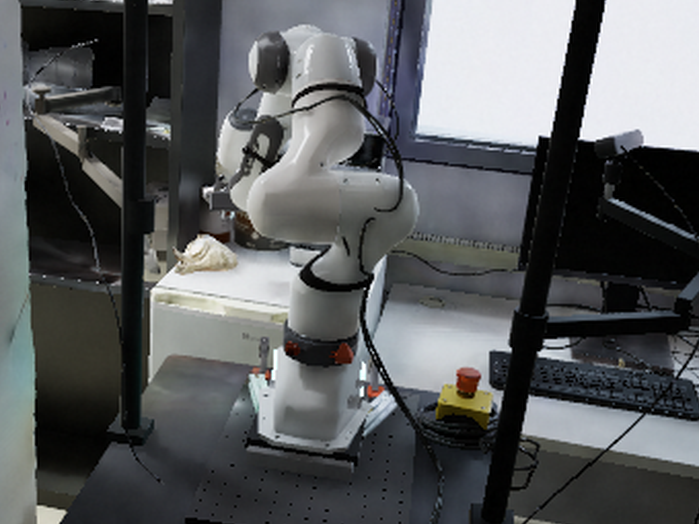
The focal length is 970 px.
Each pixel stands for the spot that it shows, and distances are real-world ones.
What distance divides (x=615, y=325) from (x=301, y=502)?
1.619ft

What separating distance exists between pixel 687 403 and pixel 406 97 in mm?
1037

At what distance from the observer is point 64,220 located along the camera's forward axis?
277.7cm

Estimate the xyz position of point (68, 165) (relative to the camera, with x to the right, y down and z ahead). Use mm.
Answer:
(-798, -275, 2718)

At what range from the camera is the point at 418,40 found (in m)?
2.555

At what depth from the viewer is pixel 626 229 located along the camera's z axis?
233.9cm

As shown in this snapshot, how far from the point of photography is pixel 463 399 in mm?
1600

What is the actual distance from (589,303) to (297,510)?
61.69 inches

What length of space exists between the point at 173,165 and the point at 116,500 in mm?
1145

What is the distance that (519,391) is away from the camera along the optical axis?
50.86 inches

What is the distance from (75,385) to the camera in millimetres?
2958

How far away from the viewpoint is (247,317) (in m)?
2.155

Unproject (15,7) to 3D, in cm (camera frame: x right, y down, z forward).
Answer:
(-45.4, -34.7, 129.9)

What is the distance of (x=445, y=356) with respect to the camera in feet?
7.663
